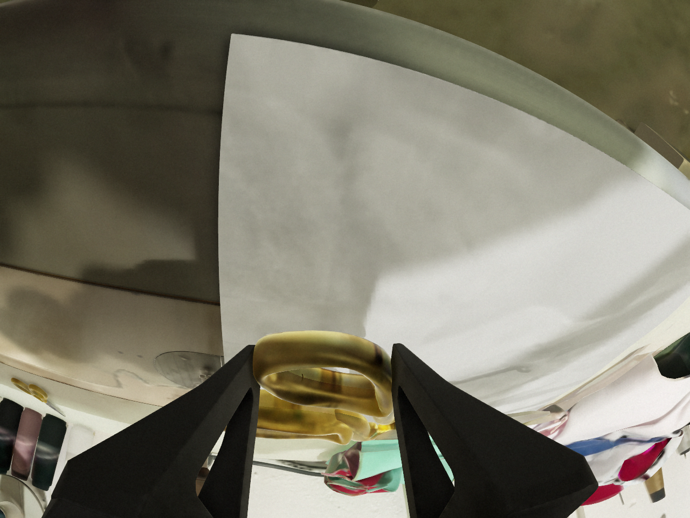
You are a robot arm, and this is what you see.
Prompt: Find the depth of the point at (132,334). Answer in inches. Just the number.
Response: 6.5

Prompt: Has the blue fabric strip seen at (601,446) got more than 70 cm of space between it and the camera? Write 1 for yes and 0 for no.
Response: 0

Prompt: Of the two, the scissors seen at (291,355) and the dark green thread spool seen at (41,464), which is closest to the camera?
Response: scissors

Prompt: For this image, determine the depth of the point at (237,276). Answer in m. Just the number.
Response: 0.129

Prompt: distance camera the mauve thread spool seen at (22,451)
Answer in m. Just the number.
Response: 0.295

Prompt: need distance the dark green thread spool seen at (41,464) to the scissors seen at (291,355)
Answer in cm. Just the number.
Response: 52.6

